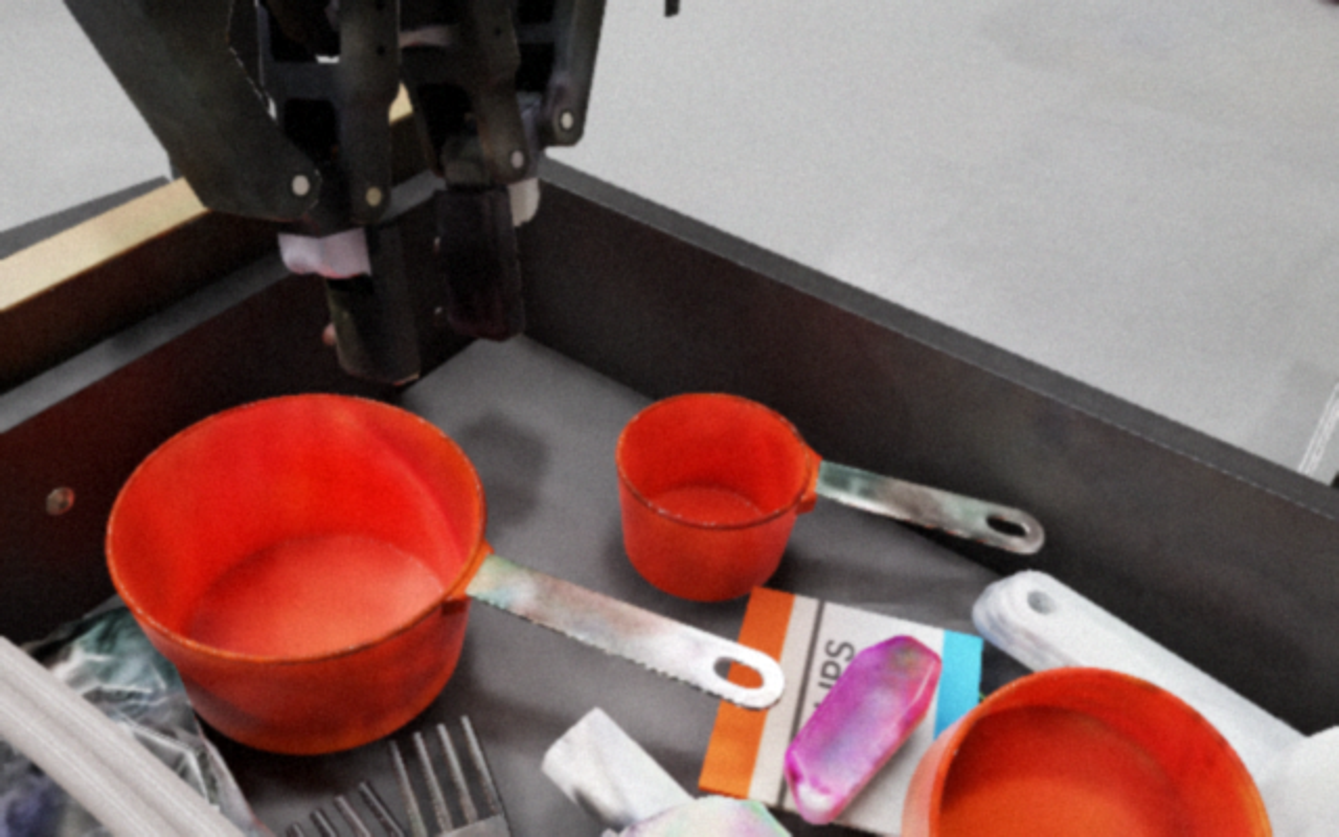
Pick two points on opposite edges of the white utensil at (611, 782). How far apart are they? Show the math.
Real size ≈ 2.0 cm
Opposite edges: (583, 811), (644, 751)
Size in the image = sqrt((644 - 583)^2 + (811 - 751)^2) = 86 px
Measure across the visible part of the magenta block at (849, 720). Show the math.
Real size ≈ 2.1 cm
Opposite edges: (822, 699), (892, 752)
Size in the image = sqrt((892 - 822)^2 + (752 - 699)^2) = 88 px
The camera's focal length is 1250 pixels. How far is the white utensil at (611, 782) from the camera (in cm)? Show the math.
Distance from the camera = focal length * real size / size in the image = 1250 * 2.0 / 86 = 29.1 cm
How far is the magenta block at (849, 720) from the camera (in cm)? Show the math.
Distance from the camera = focal length * real size / size in the image = 1250 * 2.1 / 88 = 29.8 cm
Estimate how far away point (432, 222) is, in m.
0.407
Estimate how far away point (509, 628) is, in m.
0.358
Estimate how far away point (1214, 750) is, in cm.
27.8
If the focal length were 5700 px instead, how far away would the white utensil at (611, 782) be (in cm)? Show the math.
Distance from the camera = focal length * real size / size in the image = 5700 * 2.0 / 86 = 132.6 cm
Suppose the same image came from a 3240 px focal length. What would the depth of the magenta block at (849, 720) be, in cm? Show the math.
Distance from the camera = focal length * real size / size in the image = 3240 * 2.1 / 88 = 77.3 cm
